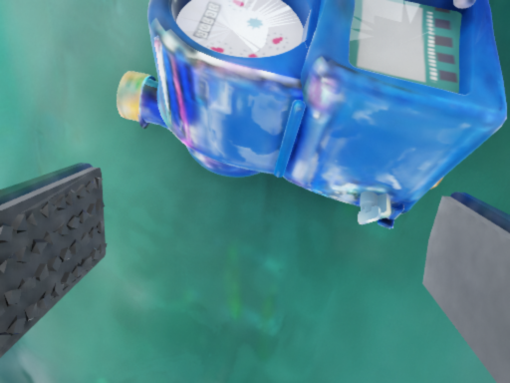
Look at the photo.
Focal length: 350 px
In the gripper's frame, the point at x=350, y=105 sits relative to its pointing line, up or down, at 2.9 cm up.
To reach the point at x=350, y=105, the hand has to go right.
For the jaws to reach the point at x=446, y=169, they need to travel 7.2 cm right, 0.3 cm up and 5.8 cm forward.
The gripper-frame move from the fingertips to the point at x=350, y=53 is 3.0 cm right, 4.7 cm up and 6.0 cm forward.
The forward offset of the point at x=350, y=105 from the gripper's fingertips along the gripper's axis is 4.6 cm.
